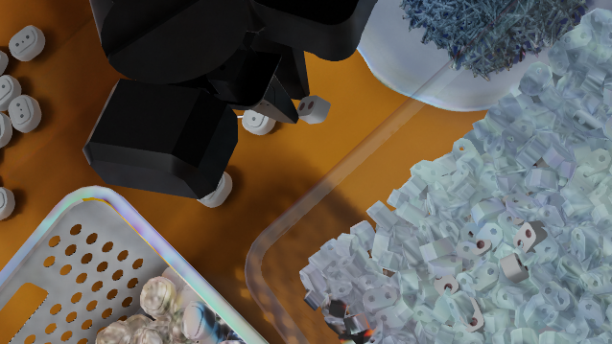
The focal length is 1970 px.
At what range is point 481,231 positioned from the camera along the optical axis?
3.187 ft

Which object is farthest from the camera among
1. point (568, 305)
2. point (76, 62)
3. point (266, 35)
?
point (76, 62)

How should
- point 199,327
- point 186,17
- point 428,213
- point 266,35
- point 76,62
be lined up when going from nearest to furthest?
point 186,17, point 266,35, point 428,213, point 199,327, point 76,62

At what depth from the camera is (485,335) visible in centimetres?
96.8

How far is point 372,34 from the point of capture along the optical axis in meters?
1.117

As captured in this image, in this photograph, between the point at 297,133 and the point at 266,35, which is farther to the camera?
the point at 297,133

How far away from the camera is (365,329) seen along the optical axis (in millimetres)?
979

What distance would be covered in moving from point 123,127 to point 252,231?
29.2 cm

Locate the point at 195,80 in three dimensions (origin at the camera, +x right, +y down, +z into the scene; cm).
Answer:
(-4.9, -4.0, 87.2)

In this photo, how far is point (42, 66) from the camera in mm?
1236

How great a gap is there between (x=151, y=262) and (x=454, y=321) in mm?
226

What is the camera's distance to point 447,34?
111.1cm

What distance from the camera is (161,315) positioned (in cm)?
112.5

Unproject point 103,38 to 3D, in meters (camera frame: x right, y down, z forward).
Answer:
(-0.077, -0.050, 0.747)

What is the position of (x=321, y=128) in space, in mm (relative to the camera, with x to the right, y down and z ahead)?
(9, -25, 1135)

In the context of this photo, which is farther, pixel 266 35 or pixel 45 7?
pixel 45 7

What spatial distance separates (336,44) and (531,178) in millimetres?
174

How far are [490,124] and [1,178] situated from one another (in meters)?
0.375

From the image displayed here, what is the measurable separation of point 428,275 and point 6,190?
33.8 centimetres

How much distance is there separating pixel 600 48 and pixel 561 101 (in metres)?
0.033

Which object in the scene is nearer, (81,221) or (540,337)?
(540,337)

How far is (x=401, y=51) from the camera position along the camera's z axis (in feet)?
3.644

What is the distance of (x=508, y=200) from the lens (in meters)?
0.968
